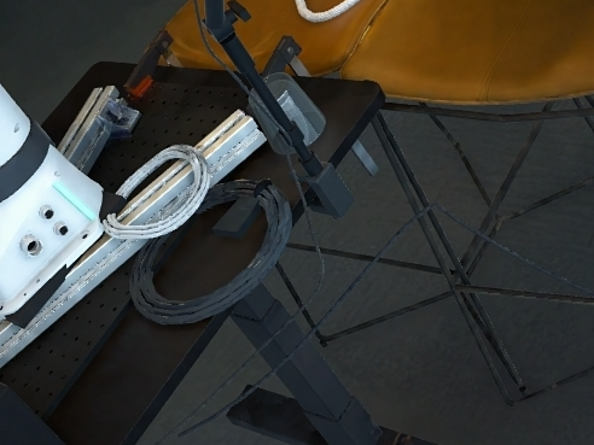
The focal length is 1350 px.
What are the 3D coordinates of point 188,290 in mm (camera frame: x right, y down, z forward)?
(-126, 79, 1575)

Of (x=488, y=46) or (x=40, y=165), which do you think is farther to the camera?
(x=488, y=46)

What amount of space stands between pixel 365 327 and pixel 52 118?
82.8 centimetres

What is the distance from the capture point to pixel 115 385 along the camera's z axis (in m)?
1.521

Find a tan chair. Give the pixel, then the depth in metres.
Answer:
(546,21), 1.802 metres

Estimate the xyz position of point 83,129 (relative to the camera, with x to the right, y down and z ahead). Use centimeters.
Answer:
(-29.3, -12.8, 184.7)

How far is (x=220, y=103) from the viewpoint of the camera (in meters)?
1.809

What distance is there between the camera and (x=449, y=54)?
1840 millimetres

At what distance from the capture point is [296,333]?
1.997 meters

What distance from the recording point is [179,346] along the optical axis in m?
1.513

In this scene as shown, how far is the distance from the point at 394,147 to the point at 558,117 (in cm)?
32.3

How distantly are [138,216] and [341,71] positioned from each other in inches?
16.21

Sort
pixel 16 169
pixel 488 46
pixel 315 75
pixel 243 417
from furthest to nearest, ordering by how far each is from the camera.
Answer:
pixel 243 417 → pixel 315 75 → pixel 488 46 → pixel 16 169

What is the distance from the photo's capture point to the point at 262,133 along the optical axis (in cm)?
168.2

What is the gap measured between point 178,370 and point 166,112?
0.488 metres

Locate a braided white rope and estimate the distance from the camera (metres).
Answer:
(324, 15), 2.029 metres

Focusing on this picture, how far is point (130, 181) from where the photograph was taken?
66.80 inches

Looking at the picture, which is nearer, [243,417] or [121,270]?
[121,270]

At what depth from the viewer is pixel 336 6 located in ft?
6.607

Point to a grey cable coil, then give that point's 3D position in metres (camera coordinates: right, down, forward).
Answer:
(196,163), at (-0.122, -0.072, 1.637)
